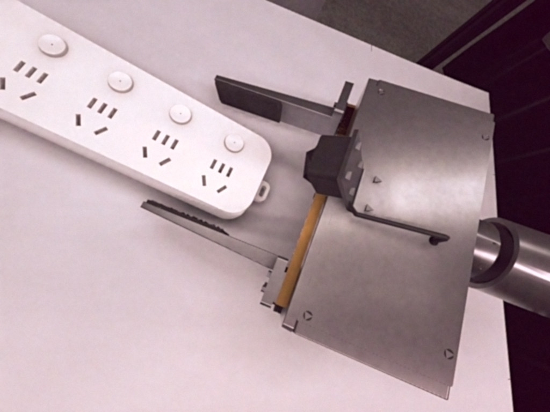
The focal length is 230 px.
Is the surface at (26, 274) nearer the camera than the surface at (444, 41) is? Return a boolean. true
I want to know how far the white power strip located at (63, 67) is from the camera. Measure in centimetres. I'd estimate 14.7 cm.
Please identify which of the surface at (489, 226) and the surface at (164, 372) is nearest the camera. The surface at (489, 226) is in front.
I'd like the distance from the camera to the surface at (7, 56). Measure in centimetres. 13.8 cm from the camera.
